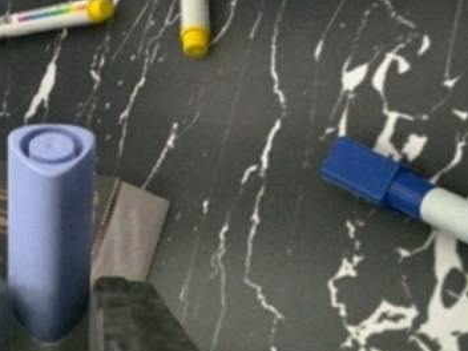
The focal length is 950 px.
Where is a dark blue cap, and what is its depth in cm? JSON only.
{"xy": [390, 186], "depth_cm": 24.8}
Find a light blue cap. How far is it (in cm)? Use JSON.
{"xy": [59, 275], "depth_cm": 13.0}
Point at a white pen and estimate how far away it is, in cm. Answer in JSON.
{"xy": [198, 4], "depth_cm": 34.8}
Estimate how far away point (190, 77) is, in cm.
34.8
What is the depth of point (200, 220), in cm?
31.5
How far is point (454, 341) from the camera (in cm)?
23.0
